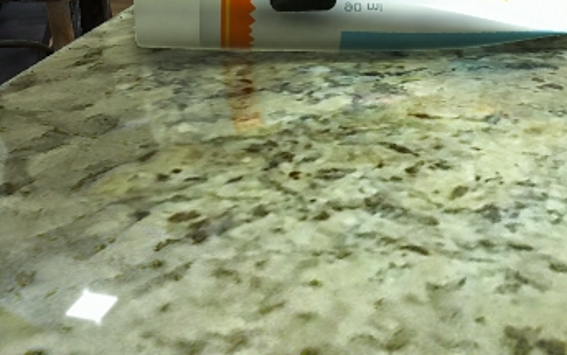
Give me the direct distance from the surface at x=350, y=222 to the surface at x=363, y=83.
A) 19.3 cm B) 9.0 cm
-> B) 9.0 cm
the surface at x=238, y=116 further from lens than the surface at x=350, y=222
A) No B) Yes
-> B) Yes
How far is the surface at x=363, y=83 from me, looking through this camera?
A) 31.2 cm B) 63.5 cm C) 15.3 cm D) 129.3 cm
-> A) 31.2 cm
Distance, the surface at x=277, y=316 to the surface at x=201, y=63?
A) 27.5 cm B) 15.5 cm
-> B) 15.5 cm
Can you tell how far the surface at x=132, y=131 is from the camera?
A) 54.7 cm B) 28.9 cm
-> B) 28.9 cm
How far into the scene is the surface at x=272, y=256, counting from the camera?
A) 55.2 cm B) 22.1 cm C) 34.9 cm D) 87.1 cm
-> B) 22.1 cm
